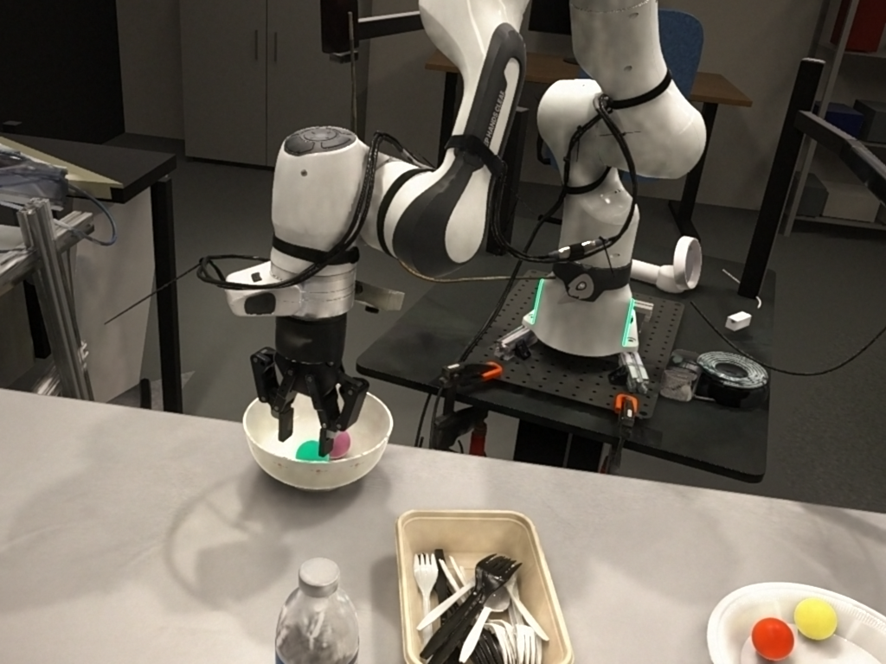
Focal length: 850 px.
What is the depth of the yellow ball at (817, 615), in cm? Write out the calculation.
Physical size ≈ 3.9 cm
Opposite edges: (801, 632), (829, 605)
Size in pixels = √((829 − 801)² + (632 − 605)²) = 39 px
Distance = focal length × physical size / size in pixels = 850 × 3.9 / 39 = 85.0 cm
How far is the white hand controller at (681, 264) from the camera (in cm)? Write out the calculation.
Physical size ≈ 12.0 cm
Opposite edges: (645, 281), (701, 256)
Size in pixels = √((701 − 645)² + (281 − 256)²) = 61 px
Distance = focal length × physical size / size in pixels = 850 × 12.0 / 61 = 167.2 cm
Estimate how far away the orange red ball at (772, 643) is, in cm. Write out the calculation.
Physical size ≈ 3.9 cm
Opposite edges: (772, 617), (772, 659)
Size in pixels = 659 − 617 = 42 px
Distance = focal length × physical size / size in pixels = 850 × 3.9 / 42 = 78.9 cm
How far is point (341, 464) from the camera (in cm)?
94.2
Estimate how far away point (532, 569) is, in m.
0.869
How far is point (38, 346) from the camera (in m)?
2.618
